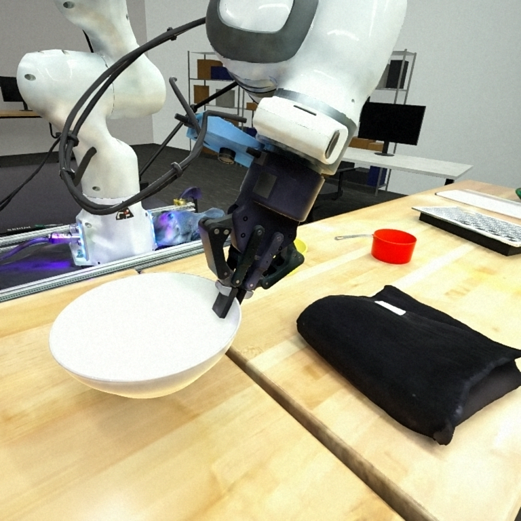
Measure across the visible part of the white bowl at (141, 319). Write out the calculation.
Real size ~ 16.8 cm
Opposite edges: (48, 335), (235, 335)
Size in the image = 235 - 48 = 187 px
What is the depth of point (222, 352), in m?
0.315
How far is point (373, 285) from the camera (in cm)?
66.0
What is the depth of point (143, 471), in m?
0.323
